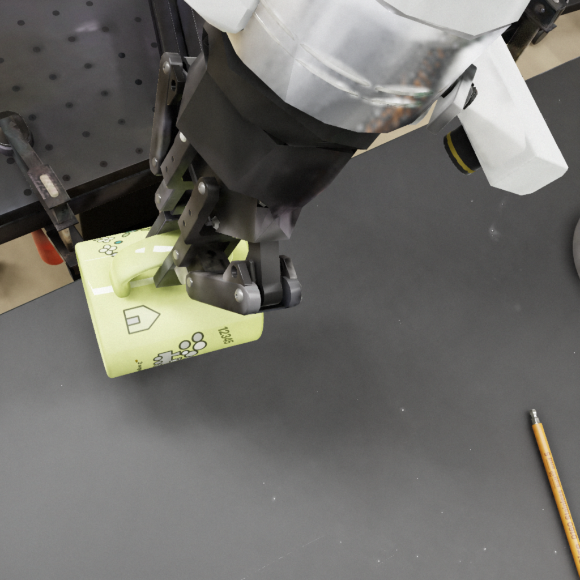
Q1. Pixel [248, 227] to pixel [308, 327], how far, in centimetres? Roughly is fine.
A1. 27

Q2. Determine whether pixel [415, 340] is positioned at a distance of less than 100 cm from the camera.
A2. yes

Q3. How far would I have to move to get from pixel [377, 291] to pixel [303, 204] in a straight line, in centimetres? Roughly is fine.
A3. 30

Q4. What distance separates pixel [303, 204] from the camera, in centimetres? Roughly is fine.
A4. 28

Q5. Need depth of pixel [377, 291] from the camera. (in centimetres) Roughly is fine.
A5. 58

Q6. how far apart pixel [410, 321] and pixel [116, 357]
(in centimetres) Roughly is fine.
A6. 26

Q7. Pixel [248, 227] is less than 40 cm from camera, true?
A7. yes

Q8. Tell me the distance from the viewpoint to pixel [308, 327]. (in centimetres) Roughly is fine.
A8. 55

